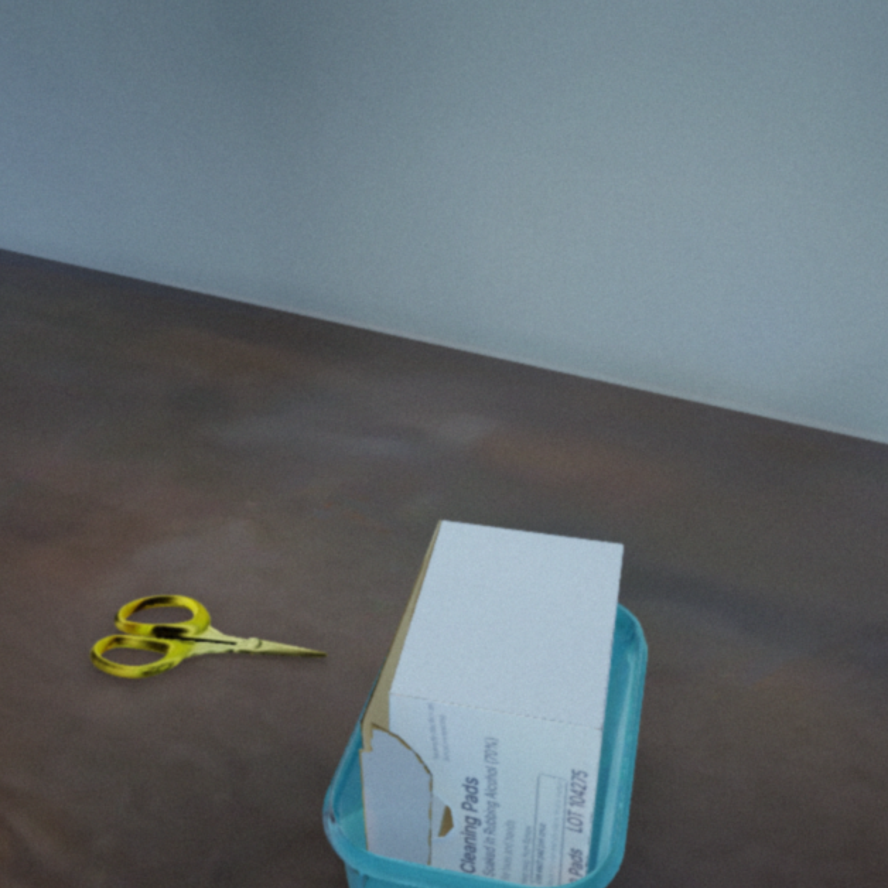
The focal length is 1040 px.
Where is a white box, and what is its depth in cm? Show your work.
Pixel: (484, 709)
Edges: (373, 690), (605, 716)
Size in pixels = √((605 − 373)² + (716 − 690)²) = 233 px
Actual size ≈ 7.2 cm
Depth = focal length × actual size / size in pixels = 1040 × 7.2 / 233 = 32.1 cm
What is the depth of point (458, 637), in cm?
32.6
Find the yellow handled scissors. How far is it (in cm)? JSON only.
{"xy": [194, 642], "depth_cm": 46.6}
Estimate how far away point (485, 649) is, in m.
0.321
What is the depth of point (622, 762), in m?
0.337
